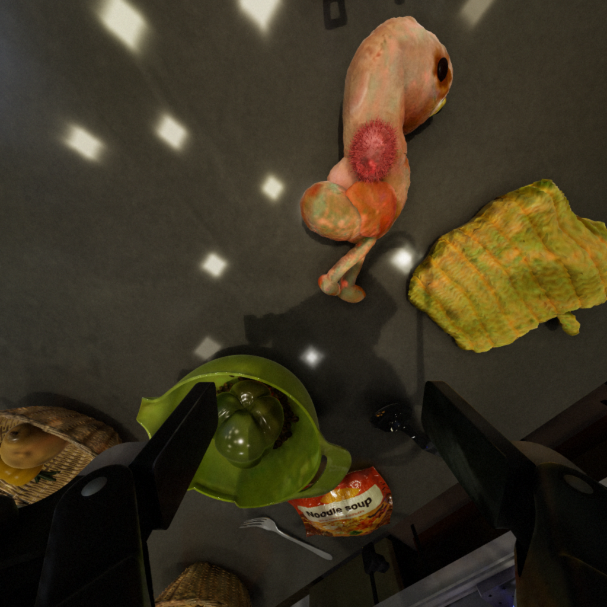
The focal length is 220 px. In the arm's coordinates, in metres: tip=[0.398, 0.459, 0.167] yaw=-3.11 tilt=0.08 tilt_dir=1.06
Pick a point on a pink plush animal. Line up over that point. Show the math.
Pink plush animal: at (379, 96)
Going straight down, the gripper lands at: (314, 292)
Error right in the picture ≈ 0.045 m
Error up in the picture ≈ 0.172 m
Picture right, in the arm's axes = (cos(yaw), sin(yaw)) = (cos(-3.11), sin(-3.11)) = (-1.000, -0.032)
Picture up, in the arm's axes = (-sin(yaw), cos(yaw)) = (0.032, -1.000)
Move = error right × picture right + error up × picture up = 0.045 × (-1.000, -0.032) + 0.172 × (0.032, -1.000) = (-0.039, -0.173) m
Goal = tip + move = (0.398, 0.459) + (-0.039, -0.173) = (0.359, 0.286) m
Length of the move = √((-0.039)² + (-0.173)²) = 0.177 m
Lined up before moving (within 0.02 m)? 0.177 ≥ 0.02, so no
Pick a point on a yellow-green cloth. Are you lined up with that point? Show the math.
Yellow-green cloth: at (513, 245)
Going straight down, the gripper lands at: (314, 292)
Error right in the picture ≈ 0.197 m
Error up in the picture ≈ 0.061 m
Picture right, in the arm's axes = (cos(yaw), sin(yaw)) = (cos(-3.11), sin(-3.11)) = (-1.000, -0.032)
Picture up, in the arm's axes = (-sin(yaw), cos(yaw)) = (0.032, -1.000)
Move = error right × picture right + error up × picture up = 0.197 × (-1.000, -0.032) + 0.061 × (0.032, -1.000) = (-0.195, -0.067) m
Goal = tip + move = (0.398, 0.459) + (-0.195, -0.067) = (0.203, 0.392) m
Length of the move = √((-0.195)² + (-0.067)²) = 0.206 m
Lined up (within 0.02 m)? 0.206 ≥ 0.02, so no
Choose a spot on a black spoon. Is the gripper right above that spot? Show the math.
Black spoon: at (394, 418)
Going straight down, the gripper lands at: (314, 292)
Error right in the picture ≈ 0.121 m
Error up in the picture ≈ -0.188 m
Picture right, in the arm's axes = (cos(yaw), sin(yaw)) = (cos(-3.11), sin(-3.11)) = (-1.000, -0.032)
Picture up, in the arm's axes = (-sin(yaw), cos(yaw)) = (0.032, -1.000)
Move = error right × picture right + error up × picture up = 0.121 × (-1.000, -0.032) + (-0.188) × (0.032, -1.000) = (-0.127, 0.184) m
Goal = tip + move = (0.398, 0.459) + (-0.127, 0.184) = (0.271, 0.643) m
Length of the move = √((-0.127)² + 0.184²) = 0.224 m
Lined up (within 0.02 m)? 0.224 ≥ 0.02, so no
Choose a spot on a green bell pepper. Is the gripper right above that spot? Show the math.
Green bell pepper: at (243, 443)
Going straight down, the gripper lands at: (314, 292)
Error right in the picture ≈ -0.072 m
Error up in the picture ≈ -0.138 m
Picture right, in the arm's axes = (cos(yaw), sin(yaw)) = (cos(-3.11), sin(-3.11)) = (-1.000, -0.032)
Picture up, in the arm's axes = (-sin(yaw), cos(yaw)) = (0.032, -1.000)
Move = error right × picture right + error up × picture up = -0.072 × (-1.000, -0.032) + (-0.138) × (0.032, -1.000) = (0.068, 0.140) m
Goal = tip + move = (0.398, 0.459) + (0.068, 0.140) = (0.466, 0.599) m
Length of the move = √(0.068² + 0.140²) = 0.156 m
Lined up (within 0.02 m)? 0.156 ≥ 0.02, so no
